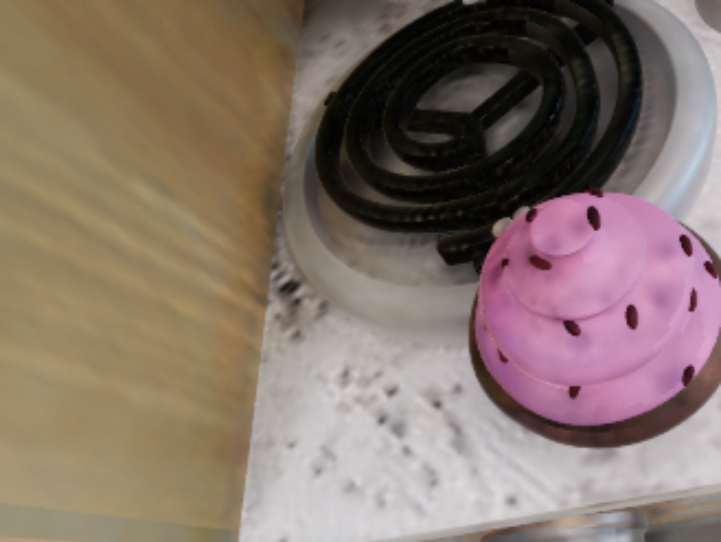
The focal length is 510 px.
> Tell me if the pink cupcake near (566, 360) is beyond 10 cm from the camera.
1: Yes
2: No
2: No
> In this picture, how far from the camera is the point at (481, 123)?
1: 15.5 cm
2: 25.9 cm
1: 15.5 cm
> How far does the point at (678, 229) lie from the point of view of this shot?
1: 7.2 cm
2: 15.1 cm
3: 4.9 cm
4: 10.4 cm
1: 7.2 cm
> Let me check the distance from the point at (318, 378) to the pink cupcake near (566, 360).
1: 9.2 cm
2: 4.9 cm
1: 9.2 cm
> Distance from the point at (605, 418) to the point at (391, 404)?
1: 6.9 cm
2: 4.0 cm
1: 6.9 cm
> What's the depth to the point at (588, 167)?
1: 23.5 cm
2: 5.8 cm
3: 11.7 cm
3: 11.7 cm
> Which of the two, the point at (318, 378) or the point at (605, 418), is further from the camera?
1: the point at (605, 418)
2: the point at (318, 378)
2: the point at (318, 378)
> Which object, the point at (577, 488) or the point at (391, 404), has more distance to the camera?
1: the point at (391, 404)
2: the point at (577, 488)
1: the point at (391, 404)
